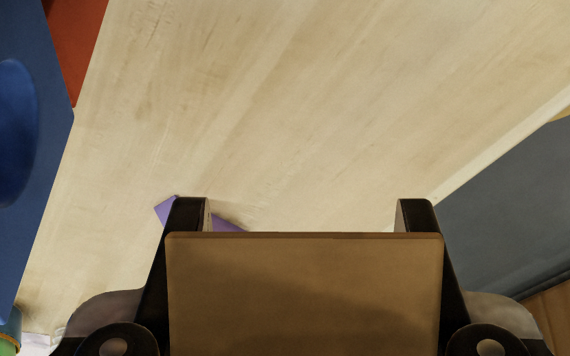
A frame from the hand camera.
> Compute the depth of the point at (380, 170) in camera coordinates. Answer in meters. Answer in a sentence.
The point at (380, 170) has a depth from the camera of 0.546 m.
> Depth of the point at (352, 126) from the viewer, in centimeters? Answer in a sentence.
The depth of the point at (352, 126) is 49.5 cm.
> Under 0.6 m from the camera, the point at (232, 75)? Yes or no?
yes
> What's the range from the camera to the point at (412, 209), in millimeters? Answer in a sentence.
The depth of the point at (412, 209) is 116 mm.
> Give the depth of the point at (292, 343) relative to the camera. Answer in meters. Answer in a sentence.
The point at (292, 343) sits 0.079 m from the camera.
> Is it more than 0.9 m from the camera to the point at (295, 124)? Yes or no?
no
